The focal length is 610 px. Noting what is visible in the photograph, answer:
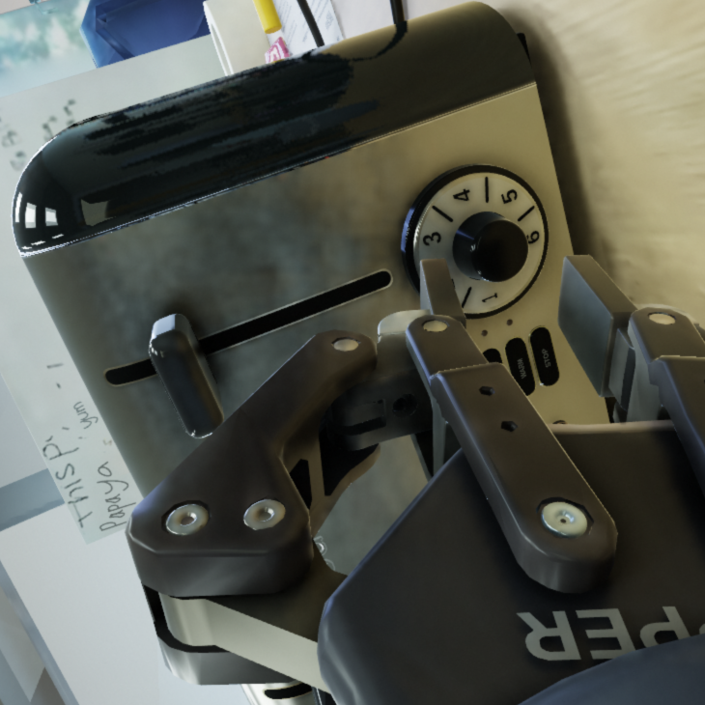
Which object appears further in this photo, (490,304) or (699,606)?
(490,304)

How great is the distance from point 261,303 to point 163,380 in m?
0.041

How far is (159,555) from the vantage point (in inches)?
3.09

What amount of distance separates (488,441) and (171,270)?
0.420 feet

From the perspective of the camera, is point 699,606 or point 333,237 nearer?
point 699,606

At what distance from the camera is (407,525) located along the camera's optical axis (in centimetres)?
8.3

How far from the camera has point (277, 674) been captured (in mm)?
90

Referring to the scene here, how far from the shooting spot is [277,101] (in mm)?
181

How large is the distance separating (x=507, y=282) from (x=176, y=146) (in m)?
0.113

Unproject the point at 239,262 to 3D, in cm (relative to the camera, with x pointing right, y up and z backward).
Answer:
(-3.4, 2.8, -18.7)

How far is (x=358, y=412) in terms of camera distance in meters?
0.121

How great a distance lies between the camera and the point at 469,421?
0.292ft

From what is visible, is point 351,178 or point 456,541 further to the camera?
point 351,178

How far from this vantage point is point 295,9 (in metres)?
0.503

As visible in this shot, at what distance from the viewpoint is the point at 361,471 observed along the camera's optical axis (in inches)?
4.93

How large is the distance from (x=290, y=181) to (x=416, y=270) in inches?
1.93

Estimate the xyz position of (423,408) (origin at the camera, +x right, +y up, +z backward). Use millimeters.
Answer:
(14, -11, -125)
